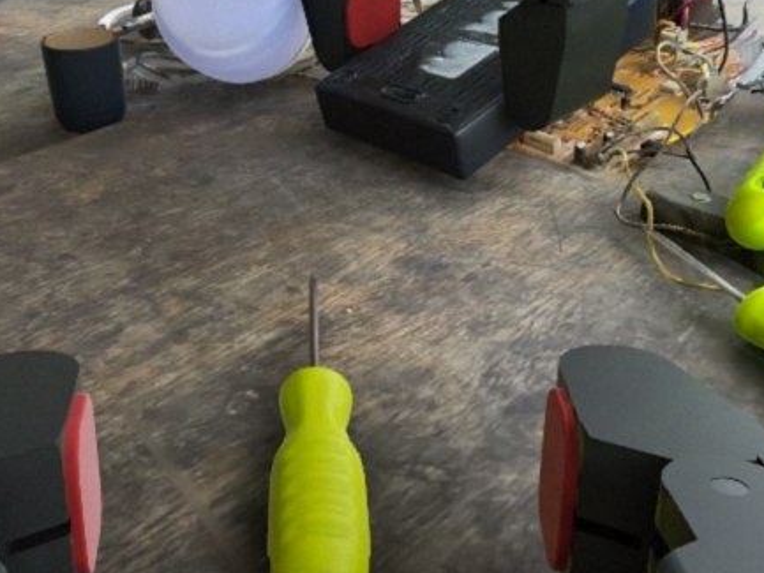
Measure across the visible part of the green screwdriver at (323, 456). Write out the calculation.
Real size: about 2.1 cm
Opposite edges: (275, 456), (359, 456)
Size in pixels = 359 - 275 = 84 px
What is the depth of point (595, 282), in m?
0.352
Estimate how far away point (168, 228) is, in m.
0.396
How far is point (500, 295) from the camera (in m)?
0.345
